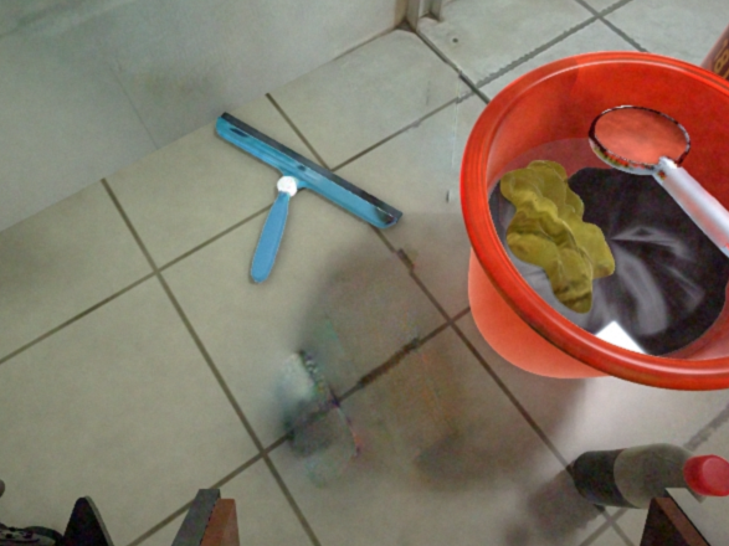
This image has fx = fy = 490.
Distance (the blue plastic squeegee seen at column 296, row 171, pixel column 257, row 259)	15.6 centimetres
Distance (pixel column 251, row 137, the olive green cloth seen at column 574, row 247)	52.6 centimetres
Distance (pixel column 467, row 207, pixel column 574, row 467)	37.6 centimetres
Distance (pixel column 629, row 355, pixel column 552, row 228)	16.4 centimetres
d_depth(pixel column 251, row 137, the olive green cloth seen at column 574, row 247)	30.6 centimetres
